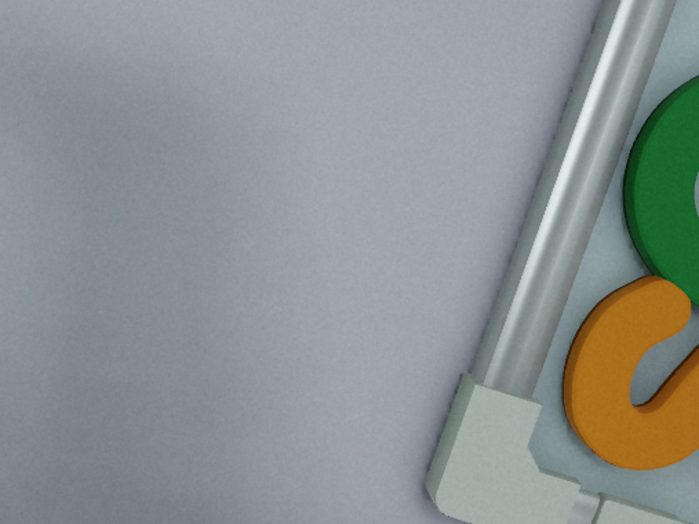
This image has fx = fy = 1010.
### Along the viewing direction, how far away is the point at x=521, y=410 (cm)? Just the number.
16

### How far into the scene is the point at x=694, y=61, counting from the camera (cm)? Just the number.
16

### What's the distance from my viewpoint to the point at x=674, y=153 (cm)? Just the number.
16

### Camera distance of the point at x=564, y=430 (cm)? Just the number.
17

### Judge whether the point at x=523, y=374 lies more than 28 cm away from the camera. Yes or no?
No

### what is distance of the point at x=480, y=506 to the camera
In cm, please. Just the number.
16

